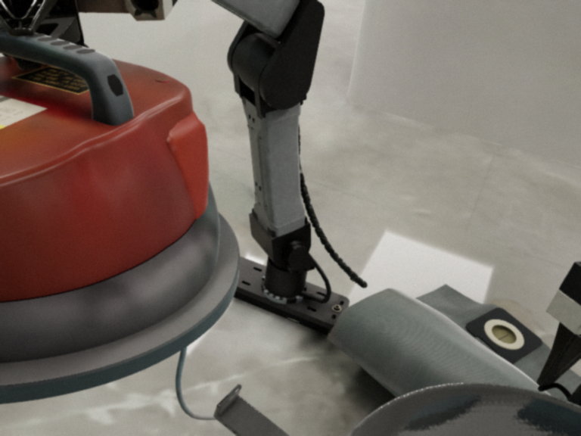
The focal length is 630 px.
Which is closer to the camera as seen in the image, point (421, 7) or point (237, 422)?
point (237, 422)

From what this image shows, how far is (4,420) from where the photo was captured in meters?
0.745

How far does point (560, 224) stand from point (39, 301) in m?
1.174

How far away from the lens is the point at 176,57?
1783 mm

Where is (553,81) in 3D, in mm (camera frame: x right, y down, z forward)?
(613, -318, 1465)

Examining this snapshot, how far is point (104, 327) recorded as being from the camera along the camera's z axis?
1.209ft

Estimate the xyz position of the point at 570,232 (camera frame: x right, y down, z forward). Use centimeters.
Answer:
(56.9, 2.8, 127.7)

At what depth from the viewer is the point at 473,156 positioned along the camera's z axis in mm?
1508

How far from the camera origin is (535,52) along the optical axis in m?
1.449

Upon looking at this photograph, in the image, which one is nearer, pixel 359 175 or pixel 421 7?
pixel 359 175

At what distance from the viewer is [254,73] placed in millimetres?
700

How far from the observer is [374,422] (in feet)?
1.452

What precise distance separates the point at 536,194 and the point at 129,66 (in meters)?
1.113

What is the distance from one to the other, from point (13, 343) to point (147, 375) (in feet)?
1.654

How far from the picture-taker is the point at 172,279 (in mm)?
406

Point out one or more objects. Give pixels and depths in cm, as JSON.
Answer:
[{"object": "grey curved cord", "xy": [178, 397], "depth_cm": 67.5}]

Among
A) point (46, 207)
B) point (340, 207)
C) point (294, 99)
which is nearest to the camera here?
point (46, 207)

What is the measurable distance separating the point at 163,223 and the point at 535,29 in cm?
127.0
